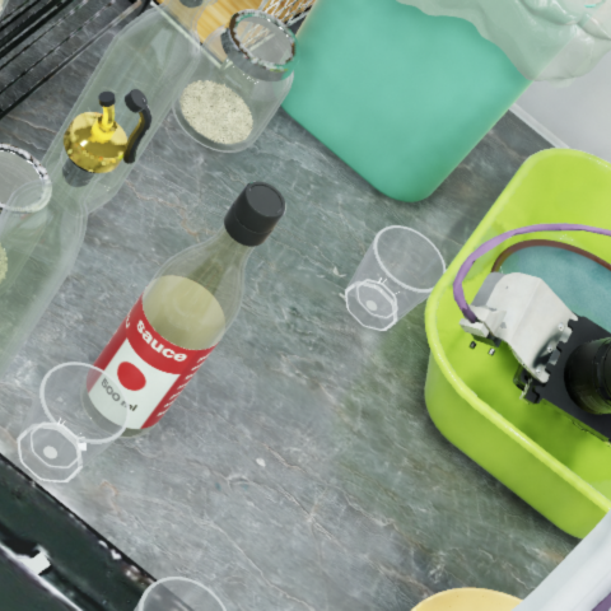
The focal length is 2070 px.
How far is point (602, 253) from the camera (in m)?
1.86
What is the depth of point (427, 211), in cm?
180.5
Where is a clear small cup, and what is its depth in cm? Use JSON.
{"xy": [390, 283], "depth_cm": 163.4}
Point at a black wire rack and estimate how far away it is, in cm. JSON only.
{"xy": [24, 97], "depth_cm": 163.3}
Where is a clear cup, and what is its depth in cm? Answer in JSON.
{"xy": [63, 421], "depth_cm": 146.4}
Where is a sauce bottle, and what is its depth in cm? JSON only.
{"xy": [190, 311], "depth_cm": 138.9}
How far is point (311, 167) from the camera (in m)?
1.77
